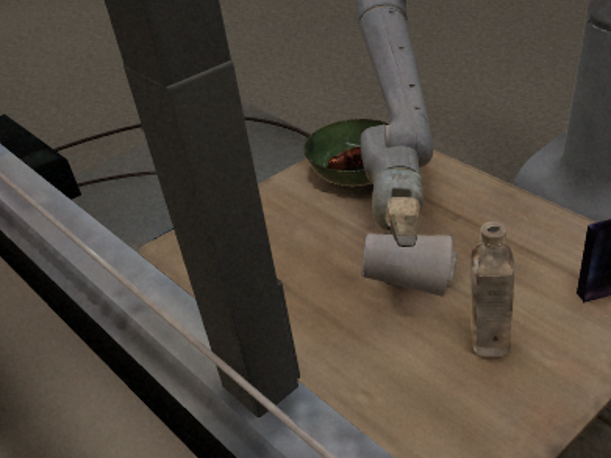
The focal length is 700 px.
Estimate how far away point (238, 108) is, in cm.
38.4
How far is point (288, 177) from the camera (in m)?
1.420
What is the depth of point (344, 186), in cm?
138.3
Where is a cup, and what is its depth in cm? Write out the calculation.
Location: (414, 274)
Edge pixels: (364, 256), (451, 266)
Size in pixels = sqrt((451 - 364)^2 + (266 - 256)^2) = 88 px
Physical size ≈ 12.4 cm
Depth = focal length * physical size / size in pixels = 700 * 12.4 / 88 = 98.6 cm
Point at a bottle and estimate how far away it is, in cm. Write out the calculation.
Location: (497, 305)
Edge pixels: (470, 299), (514, 299)
Size in pixels = 514 - 470 = 44 px
Physical size ≈ 5.8 cm
Depth = focal length * physical size / size in pixels = 700 * 5.8 / 44 = 92.3 cm
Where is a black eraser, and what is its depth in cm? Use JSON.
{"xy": [608, 247], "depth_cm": 103.5}
